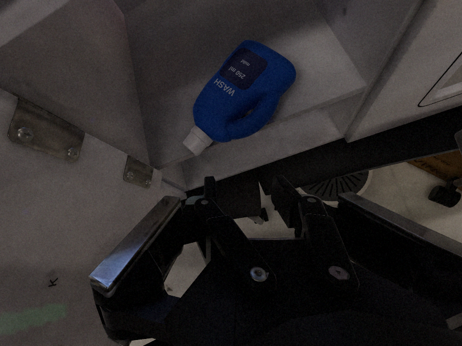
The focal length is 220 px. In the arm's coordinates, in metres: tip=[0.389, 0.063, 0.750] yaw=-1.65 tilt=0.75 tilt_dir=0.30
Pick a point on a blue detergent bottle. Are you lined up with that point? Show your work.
Blue detergent bottle: at (262, 82)
Spot straight below the gripper: (275, 228)
Offset right in the picture ≈ 0.023 m, ignoring height (the point only appears left of the landing spot because of the viewpoint)
Offset up in the picture ≈ 0.100 m
Picture right, in the arm's axes = (cos(yaw), sin(yaw)) = (cos(-1.65), sin(-1.65)) = (-0.079, -0.997)
Picture up, in the arm's axes = (-sin(yaw), cos(yaw)) = (0.997, -0.079)
Move = offset right * picture right + offset up * picture up = 0.023 * (-0.079, -0.997) + 0.100 * (0.997, -0.079) = (0.098, -0.031) m
Target = tip + move = (0.389, 0.063) + (0.098, -0.031) = (0.487, 0.032) m
Distance to move = sqrt(0.098^2 + (-0.031)^2) = 0.103 m
Lined up (within 0.02 m)? 0.103 >= 0.02, so no
